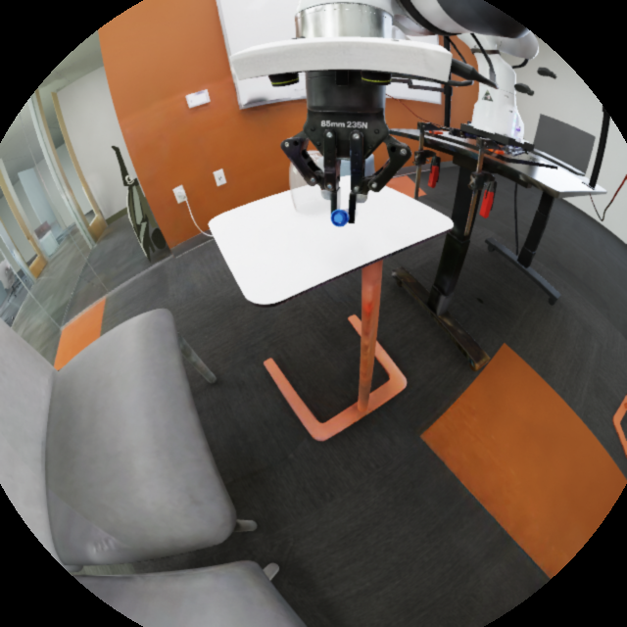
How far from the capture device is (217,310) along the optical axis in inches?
47.75

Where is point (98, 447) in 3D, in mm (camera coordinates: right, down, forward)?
(-459, 285, 324)

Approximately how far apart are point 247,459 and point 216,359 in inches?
18.34

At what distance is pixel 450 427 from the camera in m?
0.697

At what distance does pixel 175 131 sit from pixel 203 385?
1.551 m

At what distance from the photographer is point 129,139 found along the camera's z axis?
0.957m

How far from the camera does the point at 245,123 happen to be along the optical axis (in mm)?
1323

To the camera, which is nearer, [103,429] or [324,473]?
[103,429]

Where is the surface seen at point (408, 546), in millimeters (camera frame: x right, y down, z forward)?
(282, 695, 459)

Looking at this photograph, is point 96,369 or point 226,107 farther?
point 226,107

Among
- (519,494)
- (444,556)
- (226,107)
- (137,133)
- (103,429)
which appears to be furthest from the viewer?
(226,107)

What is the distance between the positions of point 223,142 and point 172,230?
2.413 feet

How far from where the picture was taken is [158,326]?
57.9 centimetres

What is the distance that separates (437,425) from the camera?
712 millimetres

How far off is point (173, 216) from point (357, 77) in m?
1.774

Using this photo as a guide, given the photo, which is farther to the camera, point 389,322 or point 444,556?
point 389,322

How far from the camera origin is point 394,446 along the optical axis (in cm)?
69.4

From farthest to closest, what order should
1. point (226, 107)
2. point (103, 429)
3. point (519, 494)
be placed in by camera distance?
point (226, 107)
point (519, 494)
point (103, 429)

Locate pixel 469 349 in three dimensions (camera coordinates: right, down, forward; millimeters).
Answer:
(588, 135, 790)

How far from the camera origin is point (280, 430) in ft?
2.552

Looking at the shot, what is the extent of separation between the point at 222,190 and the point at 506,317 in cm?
196.7

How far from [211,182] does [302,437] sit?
1686 millimetres

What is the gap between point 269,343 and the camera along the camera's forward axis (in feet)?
3.398
